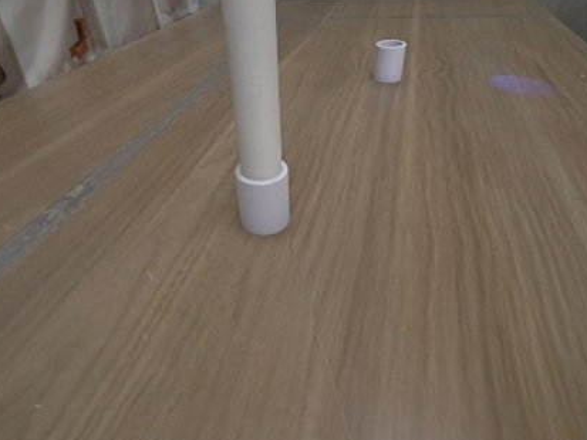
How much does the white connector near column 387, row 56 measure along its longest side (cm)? 5.4 cm.
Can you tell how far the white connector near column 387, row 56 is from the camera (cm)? 43.3 cm.
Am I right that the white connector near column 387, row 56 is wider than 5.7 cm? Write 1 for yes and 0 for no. 0
